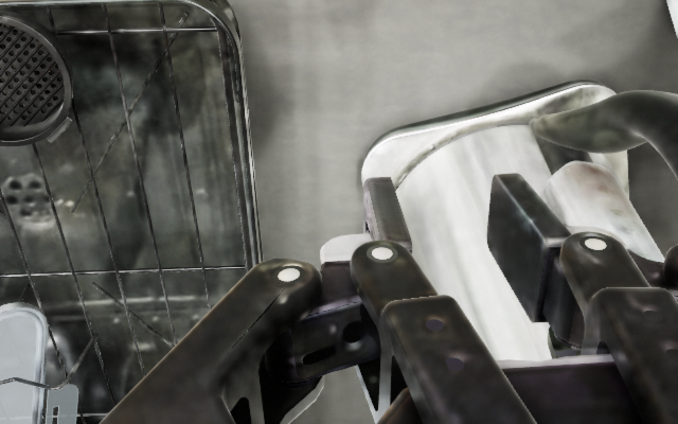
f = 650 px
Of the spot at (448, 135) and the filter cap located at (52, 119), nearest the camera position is the filter cap located at (52, 119).
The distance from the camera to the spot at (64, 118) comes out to 33.1 cm.
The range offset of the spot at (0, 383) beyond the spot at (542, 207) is 25.7 cm.
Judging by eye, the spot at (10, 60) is 32.6 cm from the camera.
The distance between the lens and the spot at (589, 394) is 9.4 cm.
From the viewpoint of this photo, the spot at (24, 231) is 42.8 cm away.
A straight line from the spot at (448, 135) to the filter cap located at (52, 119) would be 22.2 cm long.
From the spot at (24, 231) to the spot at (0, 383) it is 9.6 cm.
